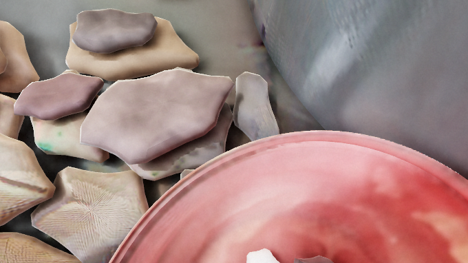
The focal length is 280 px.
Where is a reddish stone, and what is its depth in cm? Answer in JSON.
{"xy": [52, 102], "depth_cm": 10.2}
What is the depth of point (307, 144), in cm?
9.1
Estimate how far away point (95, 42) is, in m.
0.110
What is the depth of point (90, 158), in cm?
11.2
